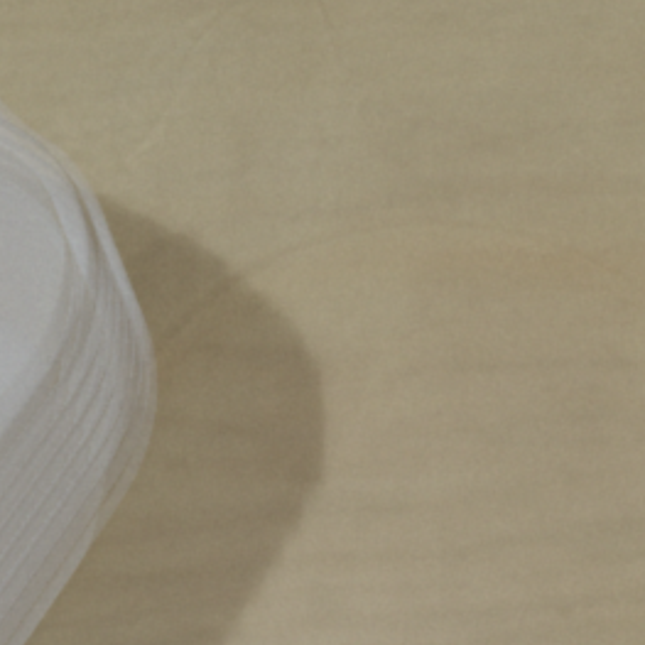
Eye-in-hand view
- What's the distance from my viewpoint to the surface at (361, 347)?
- About 37.9 cm from the camera.
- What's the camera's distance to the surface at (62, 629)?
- It's roughly 35.1 cm from the lens.
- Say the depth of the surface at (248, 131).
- 41.7 cm.
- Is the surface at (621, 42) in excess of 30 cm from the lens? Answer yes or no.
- Yes
